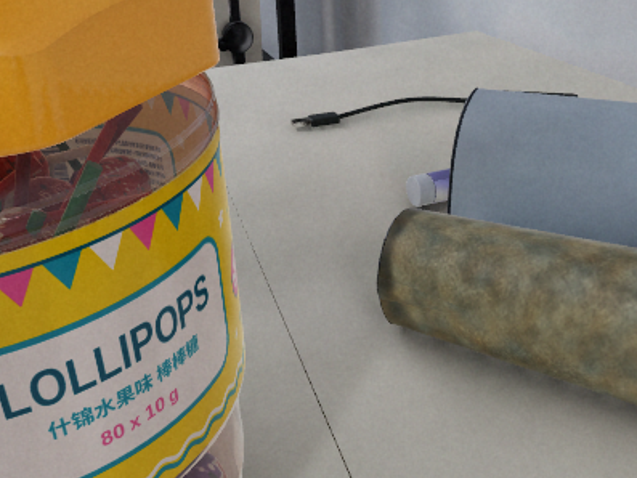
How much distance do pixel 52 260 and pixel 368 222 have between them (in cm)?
34.5

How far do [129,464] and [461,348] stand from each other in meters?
0.216

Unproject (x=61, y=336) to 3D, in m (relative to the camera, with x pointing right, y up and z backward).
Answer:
(-0.053, -0.020, -0.135)

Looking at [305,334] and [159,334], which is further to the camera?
[305,334]

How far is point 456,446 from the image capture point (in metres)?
0.290

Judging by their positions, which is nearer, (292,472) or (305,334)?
(292,472)

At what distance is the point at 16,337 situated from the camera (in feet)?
0.424

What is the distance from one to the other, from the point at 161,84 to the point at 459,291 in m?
0.202

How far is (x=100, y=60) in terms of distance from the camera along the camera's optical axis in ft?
0.402

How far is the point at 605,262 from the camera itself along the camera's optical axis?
0.954 feet

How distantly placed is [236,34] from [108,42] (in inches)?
42.38

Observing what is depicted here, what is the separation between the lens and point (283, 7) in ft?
5.241

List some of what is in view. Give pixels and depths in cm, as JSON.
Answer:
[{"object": "black cable", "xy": [308, 119], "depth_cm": 62.5}]

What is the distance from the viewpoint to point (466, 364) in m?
0.334

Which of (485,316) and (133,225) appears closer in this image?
(133,225)

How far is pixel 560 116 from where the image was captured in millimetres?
365

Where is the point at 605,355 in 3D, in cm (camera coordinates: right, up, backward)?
(11.1, -4.5, -29.0)

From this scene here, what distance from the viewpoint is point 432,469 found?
0.280 meters
